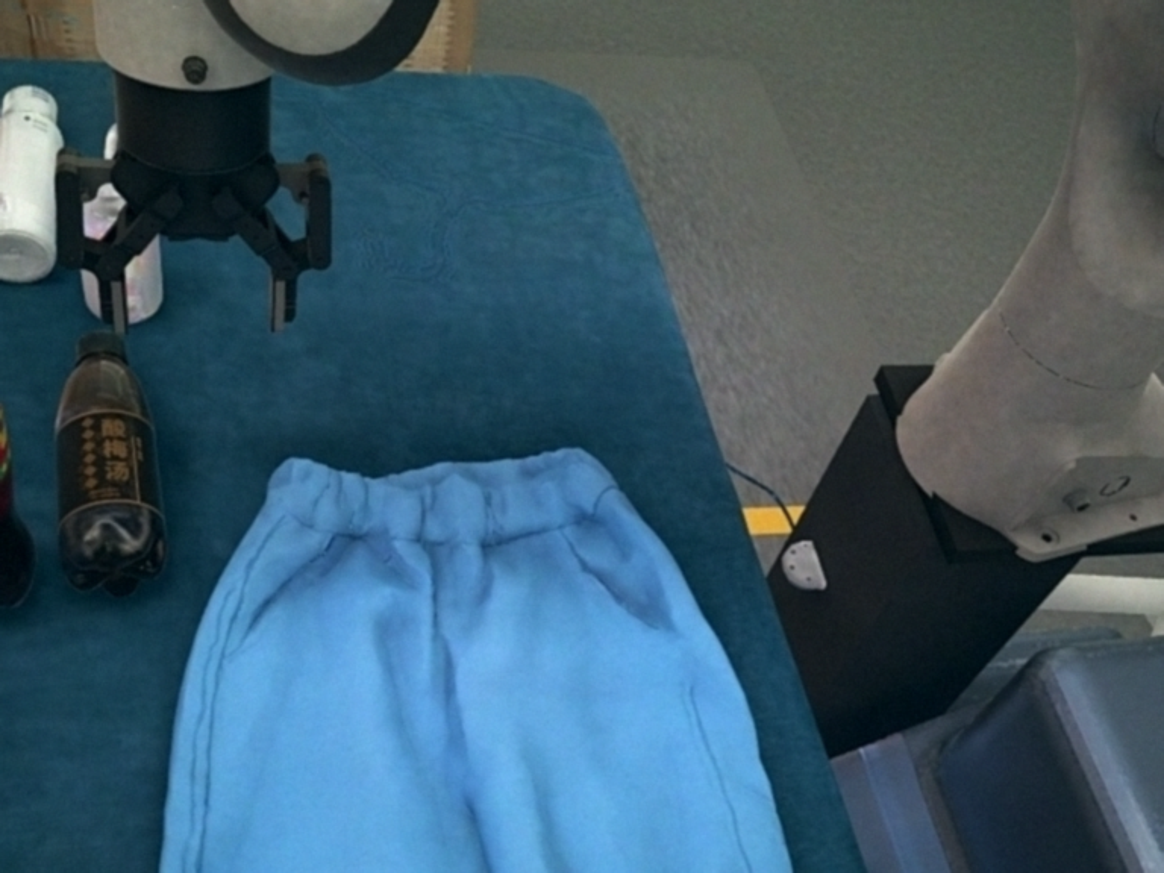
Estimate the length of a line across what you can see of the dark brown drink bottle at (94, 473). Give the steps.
Real span ≈ 5.7 cm
Edges: (56, 475), (158, 470)
Span in pixels = √((158 − 56)² + (475 − 470)²) = 102 px
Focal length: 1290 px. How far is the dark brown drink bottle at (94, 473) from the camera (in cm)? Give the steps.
Distance = focal length × real span ÷ span in pixels = 1290 × 5.7 ÷ 102 = 72.1 cm
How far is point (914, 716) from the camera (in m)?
1.154
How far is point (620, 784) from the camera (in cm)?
71.9
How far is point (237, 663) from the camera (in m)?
0.718
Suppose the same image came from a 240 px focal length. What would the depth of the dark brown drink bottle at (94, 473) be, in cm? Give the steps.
Distance = focal length × real span ÷ span in pixels = 240 × 5.7 ÷ 102 = 13.4 cm
